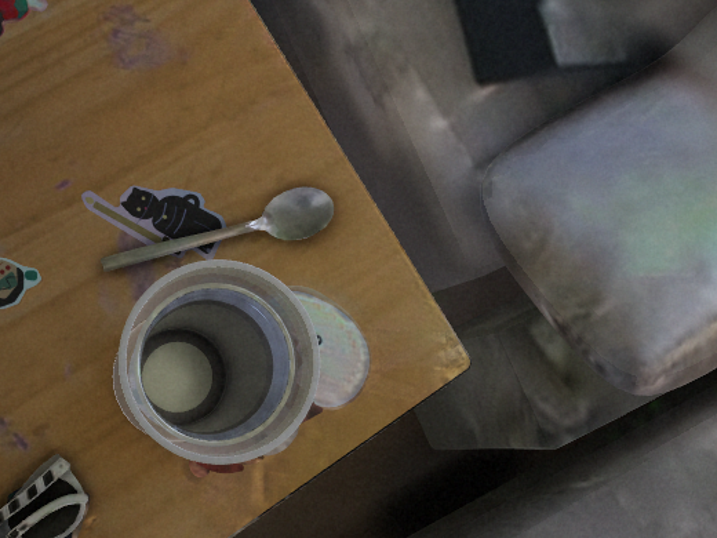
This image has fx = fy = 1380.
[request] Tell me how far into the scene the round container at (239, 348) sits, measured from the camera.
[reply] 899 mm
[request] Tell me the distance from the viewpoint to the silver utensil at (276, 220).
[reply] 964 mm
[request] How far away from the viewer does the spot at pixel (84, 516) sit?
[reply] 899 mm
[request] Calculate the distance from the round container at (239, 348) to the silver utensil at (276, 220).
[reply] 109 mm
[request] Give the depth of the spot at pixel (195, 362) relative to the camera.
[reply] 930 mm
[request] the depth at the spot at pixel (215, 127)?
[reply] 960 mm
